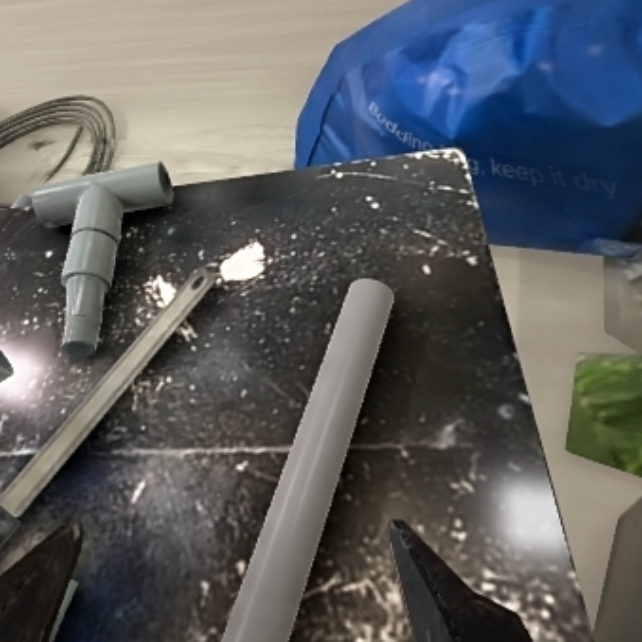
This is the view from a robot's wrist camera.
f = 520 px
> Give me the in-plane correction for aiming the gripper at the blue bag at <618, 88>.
Right by 274 millimeters / up by 136 millimeters
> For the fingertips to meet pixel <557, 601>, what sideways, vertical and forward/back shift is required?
Right by 131 millimeters / down by 96 millimeters / forward by 72 millimeters
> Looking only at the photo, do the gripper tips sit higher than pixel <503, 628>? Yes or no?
Yes
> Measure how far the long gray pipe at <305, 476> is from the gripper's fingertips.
128 millimeters
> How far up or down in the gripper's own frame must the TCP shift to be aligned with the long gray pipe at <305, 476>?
Down by 60 millimeters
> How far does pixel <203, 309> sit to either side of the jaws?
Left by 34 millimeters
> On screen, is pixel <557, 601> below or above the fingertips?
Below
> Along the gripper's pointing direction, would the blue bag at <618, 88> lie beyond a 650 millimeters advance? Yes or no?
No
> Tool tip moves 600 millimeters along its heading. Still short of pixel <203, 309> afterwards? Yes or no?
No
